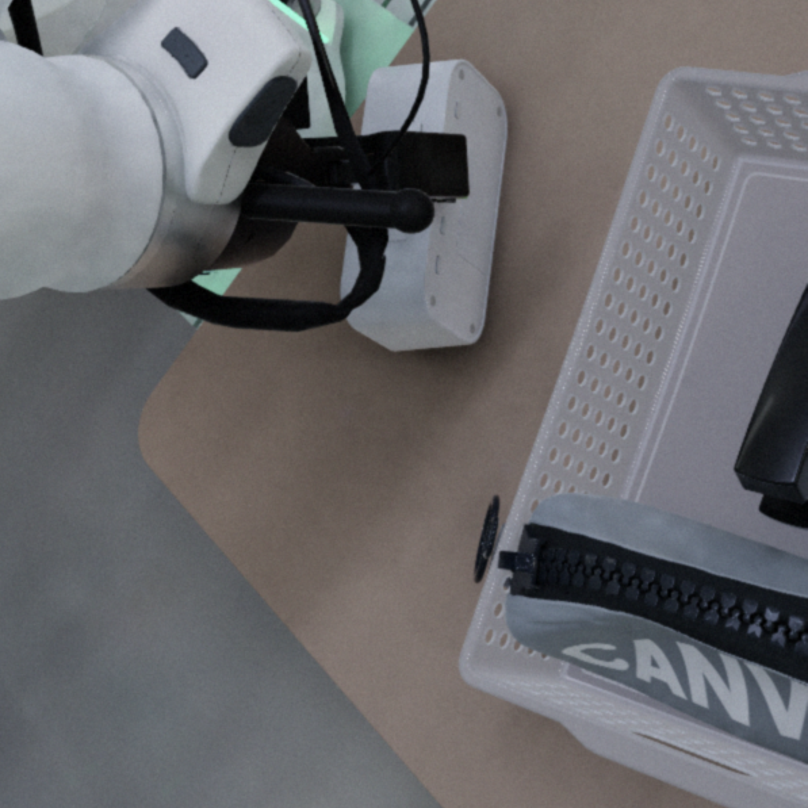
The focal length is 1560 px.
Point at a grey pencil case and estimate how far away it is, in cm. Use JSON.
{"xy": [742, 634], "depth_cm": 58.9}
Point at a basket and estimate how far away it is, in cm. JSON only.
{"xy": [722, 337], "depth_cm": 71.9}
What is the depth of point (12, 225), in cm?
51.3
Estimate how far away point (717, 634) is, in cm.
59.4
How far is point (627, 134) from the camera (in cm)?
77.4
